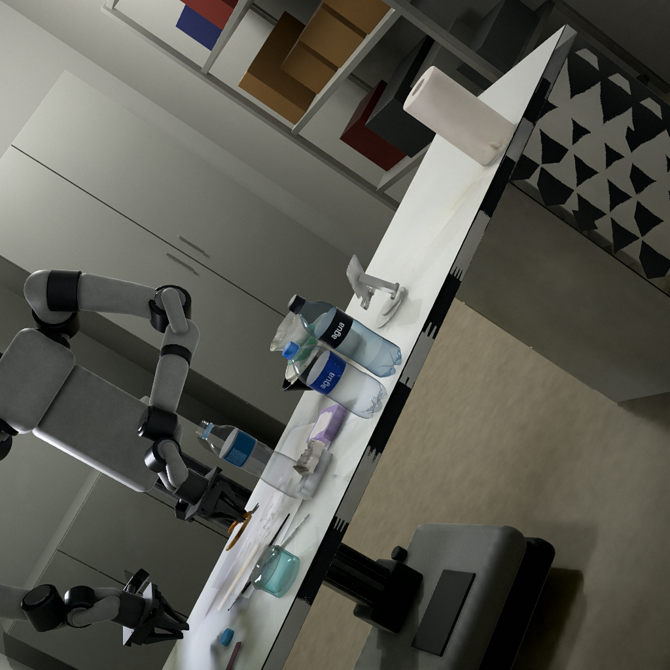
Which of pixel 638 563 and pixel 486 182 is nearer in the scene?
pixel 486 182

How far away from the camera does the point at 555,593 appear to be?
2.157m

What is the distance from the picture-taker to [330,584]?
224.6 cm

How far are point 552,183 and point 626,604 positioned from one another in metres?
0.886

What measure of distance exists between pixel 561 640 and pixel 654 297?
786 mm

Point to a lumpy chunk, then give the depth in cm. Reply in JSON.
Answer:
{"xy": [312, 451], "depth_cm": 165.2}

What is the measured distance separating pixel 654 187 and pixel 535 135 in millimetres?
311

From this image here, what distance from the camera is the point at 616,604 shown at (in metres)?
1.952

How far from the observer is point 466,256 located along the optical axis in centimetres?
173.3

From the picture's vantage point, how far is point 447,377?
3471mm

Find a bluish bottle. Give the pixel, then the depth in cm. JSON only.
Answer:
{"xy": [358, 350], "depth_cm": 158.5}

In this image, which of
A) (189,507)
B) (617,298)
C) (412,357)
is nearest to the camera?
(412,357)

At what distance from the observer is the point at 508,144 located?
1776 millimetres

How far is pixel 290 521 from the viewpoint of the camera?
167.4 centimetres

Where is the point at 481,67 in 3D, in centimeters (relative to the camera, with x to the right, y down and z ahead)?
(45.2, -82.6, 285.0)

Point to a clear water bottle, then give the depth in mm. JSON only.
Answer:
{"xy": [281, 465], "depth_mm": 1668}

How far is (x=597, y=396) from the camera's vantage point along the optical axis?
8.122 ft

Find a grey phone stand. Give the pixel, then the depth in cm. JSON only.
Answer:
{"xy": [388, 309], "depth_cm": 184.5}

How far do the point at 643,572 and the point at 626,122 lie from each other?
38.76 inches

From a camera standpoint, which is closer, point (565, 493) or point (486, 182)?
point (486, 182)

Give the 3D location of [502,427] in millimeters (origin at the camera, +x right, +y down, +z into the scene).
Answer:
(518, 287, 2858)
